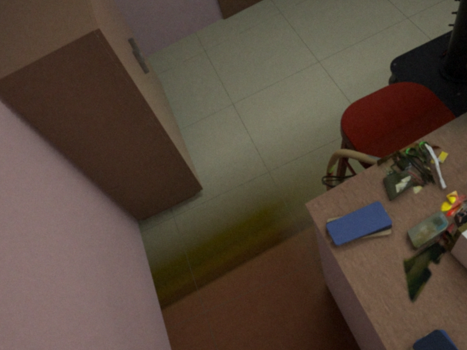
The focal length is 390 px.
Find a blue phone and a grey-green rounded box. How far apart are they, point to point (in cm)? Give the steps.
Blue phone: at (351, 226), depth ~ 109.4 cm
Grey-green rounded box: at (438, 223), depth ~ 103.0 cm
Difference across the image ~ 21.4 cm
Depth difference = 109.4 - 103.0 = 6.4 cm
Distance = sqrt(difference across the image**2 + depth difference**2) = sqrt(21.4**2 + 6.4**2) = 22.3 cm
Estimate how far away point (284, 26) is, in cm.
266.8
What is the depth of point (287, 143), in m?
2.226
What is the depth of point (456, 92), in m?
1.640
